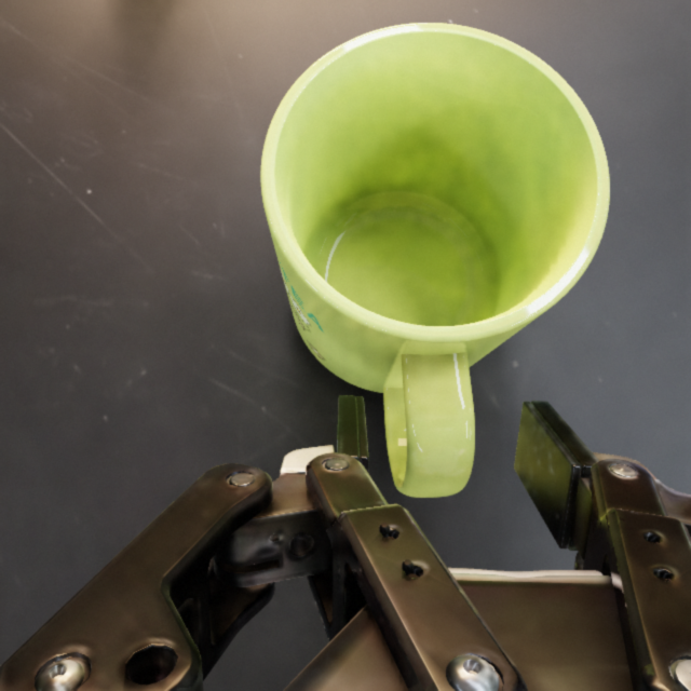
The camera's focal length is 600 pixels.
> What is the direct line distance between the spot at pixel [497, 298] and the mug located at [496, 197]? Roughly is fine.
0.04 meters.
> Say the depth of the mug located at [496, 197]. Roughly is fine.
0.21 meters.
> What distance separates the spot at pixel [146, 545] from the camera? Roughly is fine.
0.09 meters.
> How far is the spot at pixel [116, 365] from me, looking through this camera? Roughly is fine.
0.23 meters.
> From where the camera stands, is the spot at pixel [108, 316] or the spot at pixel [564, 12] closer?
The spot at pixel [108, 316].
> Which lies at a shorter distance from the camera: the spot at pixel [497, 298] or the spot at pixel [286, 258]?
The spot at pixel [286, 258].
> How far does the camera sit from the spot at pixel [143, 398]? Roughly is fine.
0.23 meters.
